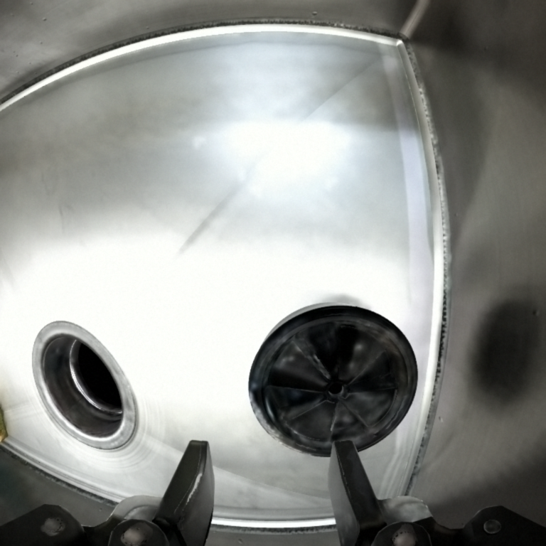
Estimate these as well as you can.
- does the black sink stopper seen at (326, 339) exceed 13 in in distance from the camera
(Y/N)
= N
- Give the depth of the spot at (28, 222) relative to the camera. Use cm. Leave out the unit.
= 15.0
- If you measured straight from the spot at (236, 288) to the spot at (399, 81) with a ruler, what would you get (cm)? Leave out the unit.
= 18.5
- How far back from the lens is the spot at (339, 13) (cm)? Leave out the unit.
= 12.1
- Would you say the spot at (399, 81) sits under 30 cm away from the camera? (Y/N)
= Y
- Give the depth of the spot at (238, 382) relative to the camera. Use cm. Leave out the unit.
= 15.2
